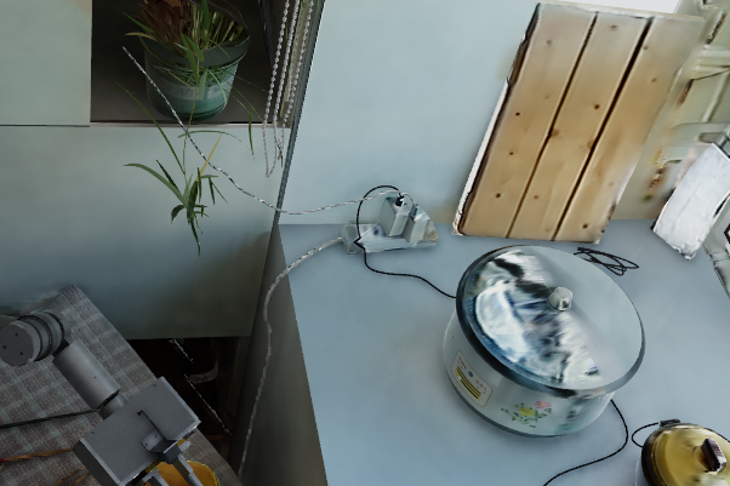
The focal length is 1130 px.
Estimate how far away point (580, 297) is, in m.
1.663
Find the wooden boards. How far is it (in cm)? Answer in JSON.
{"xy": [588, 106], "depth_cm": 177.5}
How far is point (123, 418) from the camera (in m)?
1.488
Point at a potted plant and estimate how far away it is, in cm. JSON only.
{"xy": [177, 49], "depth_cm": 158.9}
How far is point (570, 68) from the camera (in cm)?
171.9
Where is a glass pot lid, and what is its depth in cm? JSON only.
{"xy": [559, 320], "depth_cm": 162.5}
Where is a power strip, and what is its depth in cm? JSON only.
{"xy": [415, 226], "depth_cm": 185.3}
